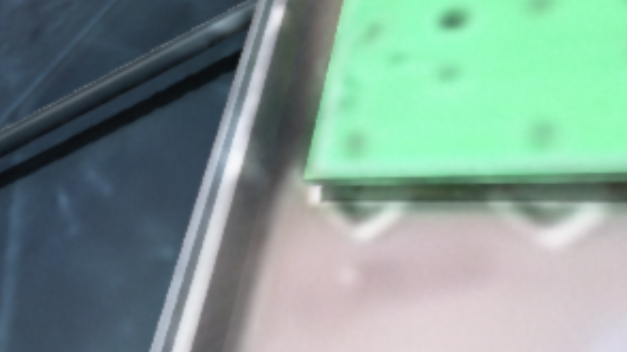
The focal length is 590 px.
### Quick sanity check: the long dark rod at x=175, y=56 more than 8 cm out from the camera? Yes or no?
Yes

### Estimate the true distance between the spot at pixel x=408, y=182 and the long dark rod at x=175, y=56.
6.7 cm

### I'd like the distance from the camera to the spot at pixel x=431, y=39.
7.9 cm

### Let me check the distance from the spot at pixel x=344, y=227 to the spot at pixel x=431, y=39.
2.6 cm

